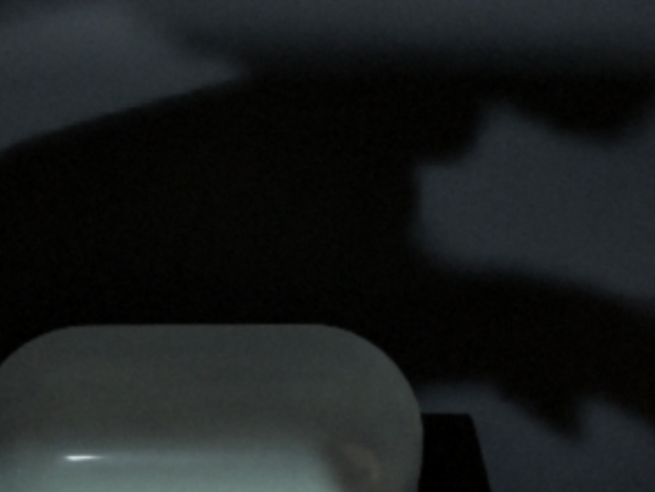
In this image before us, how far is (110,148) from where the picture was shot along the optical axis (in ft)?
0.311

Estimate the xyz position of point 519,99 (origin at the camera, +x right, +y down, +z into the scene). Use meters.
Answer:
(0.019, -0.015, 0.099)

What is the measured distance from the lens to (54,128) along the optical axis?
3.54 inches

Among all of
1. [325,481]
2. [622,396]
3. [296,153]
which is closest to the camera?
[325,481]

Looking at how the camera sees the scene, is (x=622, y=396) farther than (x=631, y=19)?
Yes

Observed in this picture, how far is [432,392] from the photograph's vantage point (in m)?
0.132

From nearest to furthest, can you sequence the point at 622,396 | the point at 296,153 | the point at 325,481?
1. the point at 325,481
2. the point at 296,153
3. the point at 622,396

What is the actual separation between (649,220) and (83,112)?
6.0 centimetres

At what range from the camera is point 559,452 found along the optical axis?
0.138m

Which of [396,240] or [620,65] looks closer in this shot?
[620,65]

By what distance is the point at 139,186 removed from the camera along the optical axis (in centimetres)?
10.0

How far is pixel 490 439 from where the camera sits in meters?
0.137

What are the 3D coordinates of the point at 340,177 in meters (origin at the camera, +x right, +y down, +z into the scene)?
(0.001, -0.008, 0.107)

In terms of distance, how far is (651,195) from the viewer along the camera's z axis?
0.102 meters

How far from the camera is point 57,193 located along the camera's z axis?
0.097 meters

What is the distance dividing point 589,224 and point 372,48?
3.3 cm

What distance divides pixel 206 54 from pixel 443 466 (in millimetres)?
45

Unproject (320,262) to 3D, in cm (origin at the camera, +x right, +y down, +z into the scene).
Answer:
(-0.1, 0.2, 11.6)

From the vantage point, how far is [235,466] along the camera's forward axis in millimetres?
82

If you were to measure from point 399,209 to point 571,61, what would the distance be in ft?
0.089

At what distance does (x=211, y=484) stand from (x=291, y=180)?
0.037 metres

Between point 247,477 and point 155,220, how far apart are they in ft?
0.112
